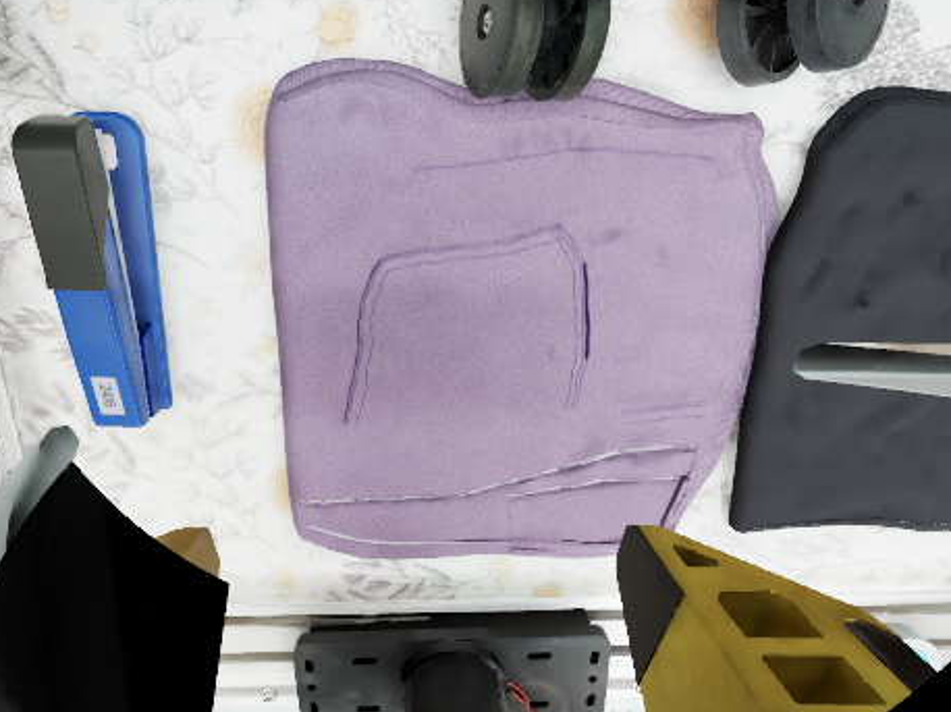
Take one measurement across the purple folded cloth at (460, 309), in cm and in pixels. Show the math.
Real span ≈ 25.8 cm
Edges: (274, 309), (759, 309)
Span in pixels = 759 - 274 = 485 px
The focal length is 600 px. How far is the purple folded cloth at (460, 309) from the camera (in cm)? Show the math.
Distance from the camera = focal length · real span / span in pixels = 600 · 25.8 / 485 = 31.9 cm
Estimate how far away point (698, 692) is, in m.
0.086
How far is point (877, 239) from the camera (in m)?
0.299
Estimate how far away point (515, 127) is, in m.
0.288
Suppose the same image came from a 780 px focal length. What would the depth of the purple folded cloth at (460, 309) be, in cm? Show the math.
Distance from the camera = focal length · real span / span in pixels = 780 · 25.8 / 485 = 41.5 cm
